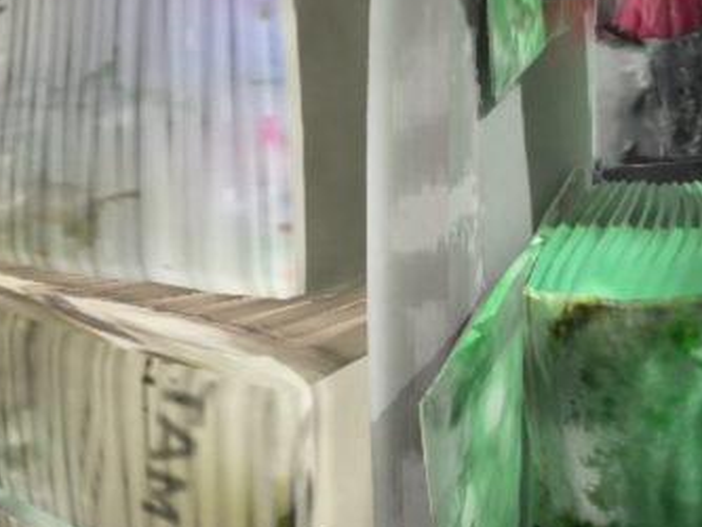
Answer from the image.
- What's the depth to the flat green square at pixel (x=464, y=443)?
[1] 12cm
[2] 8cm
[3] 5cm
[4] 17cm
- [1] 12cm
- Does the point at (x=530, y=485) lie farther from the camera than the point at (x=64, y=334)?
[1] No
[2] Yes
- [1] No
- Which is the closer of the two, the point at (x=41, y=36) or the point at (x=667, y=304)?
[1] the point at (x=667, y=304)
[2] the point at (x=41, y=36)
- [1] the point at (x=667, y=304)
- Depth of the point at (x=20, y=140) minus depth of the point at (x=245, y=228)?
[1] 5cm
[2] 4cm
[3] 2cm
[4] 7cm
- [2] 4cm
- Estimate how far from the lens the point at (x=488, y=340) is.
[1] 26cm
[2] 13cm
- [2] 13cm
